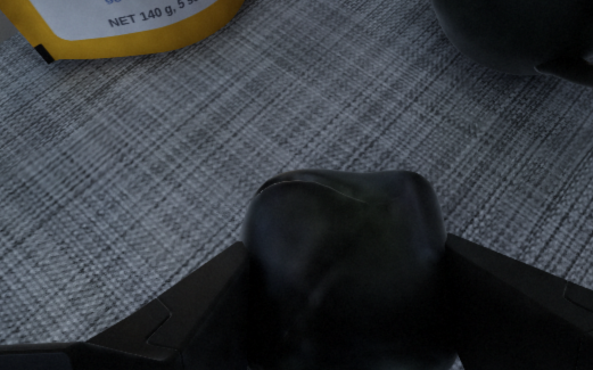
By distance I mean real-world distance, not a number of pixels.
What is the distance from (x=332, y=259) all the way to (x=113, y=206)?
5.44 inches

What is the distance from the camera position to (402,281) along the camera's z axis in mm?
91

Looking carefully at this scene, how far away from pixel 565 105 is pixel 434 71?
0.061 metres

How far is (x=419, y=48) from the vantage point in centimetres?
24.1

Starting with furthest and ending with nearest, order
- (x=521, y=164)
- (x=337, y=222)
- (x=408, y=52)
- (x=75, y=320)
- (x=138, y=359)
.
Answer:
(x=408, y=52)
(x=521, y=164)
(x=75, y=320)
(x=337, y=222)
(x=138, y=359)

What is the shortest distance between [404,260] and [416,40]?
0.178 m

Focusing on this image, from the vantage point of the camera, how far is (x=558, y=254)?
0.618 feet

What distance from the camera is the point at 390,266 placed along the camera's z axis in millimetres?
92

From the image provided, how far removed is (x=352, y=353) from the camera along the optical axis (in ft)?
0.292

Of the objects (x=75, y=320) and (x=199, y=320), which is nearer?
(x=199, y=320)

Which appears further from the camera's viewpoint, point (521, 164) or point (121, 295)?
point (521, 164)

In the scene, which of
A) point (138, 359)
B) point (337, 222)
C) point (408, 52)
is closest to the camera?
point (138, 359)

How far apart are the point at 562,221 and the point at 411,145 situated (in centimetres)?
6.8

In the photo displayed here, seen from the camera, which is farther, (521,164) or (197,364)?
(521,164)

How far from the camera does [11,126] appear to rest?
223mm

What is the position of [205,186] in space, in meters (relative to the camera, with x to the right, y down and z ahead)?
(-0.039, 0.001, 0.206)

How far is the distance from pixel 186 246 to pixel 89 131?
76 mm

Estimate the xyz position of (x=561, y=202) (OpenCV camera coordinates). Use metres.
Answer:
(0.109, 0.007, 0.199)

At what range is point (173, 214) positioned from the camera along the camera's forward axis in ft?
0.656

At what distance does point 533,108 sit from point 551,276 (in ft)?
0.539

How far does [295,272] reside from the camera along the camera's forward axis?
9.2 centimetres

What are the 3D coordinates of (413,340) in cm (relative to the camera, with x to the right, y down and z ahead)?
(2.2, 2.9, 9.1)

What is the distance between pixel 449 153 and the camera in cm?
21.1
